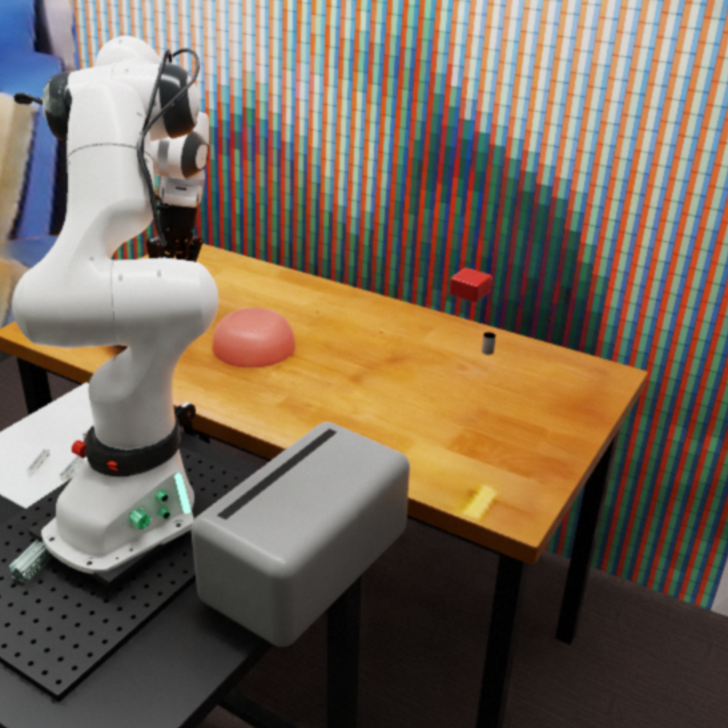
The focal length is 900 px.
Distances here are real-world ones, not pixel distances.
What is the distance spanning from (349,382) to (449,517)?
407mm

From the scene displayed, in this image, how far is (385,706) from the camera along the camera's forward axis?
6.487 ft

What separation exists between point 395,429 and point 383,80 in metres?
0.907

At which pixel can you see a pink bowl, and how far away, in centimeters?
(265, 333), 176.1 centimeters

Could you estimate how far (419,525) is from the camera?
8.159 feet

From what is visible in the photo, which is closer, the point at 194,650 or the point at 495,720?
the point at 194,650

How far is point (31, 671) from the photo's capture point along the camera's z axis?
1.107 metres

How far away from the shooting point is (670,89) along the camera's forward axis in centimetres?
178.1

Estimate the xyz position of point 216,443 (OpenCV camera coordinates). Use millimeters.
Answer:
(-456, 246, 2782)

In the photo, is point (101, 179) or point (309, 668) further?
point (309, 668)

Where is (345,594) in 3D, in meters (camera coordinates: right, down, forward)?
(-0.029, 0.361, 1.411)

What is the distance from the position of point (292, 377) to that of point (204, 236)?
0.938 meters

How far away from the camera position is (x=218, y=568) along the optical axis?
114.8cm

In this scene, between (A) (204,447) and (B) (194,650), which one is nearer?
(B) (194,650)

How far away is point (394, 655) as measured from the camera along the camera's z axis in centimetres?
209.8

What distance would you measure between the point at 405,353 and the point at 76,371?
0.649 meters

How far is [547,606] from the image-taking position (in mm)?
2242

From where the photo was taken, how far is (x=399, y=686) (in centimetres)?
202.4
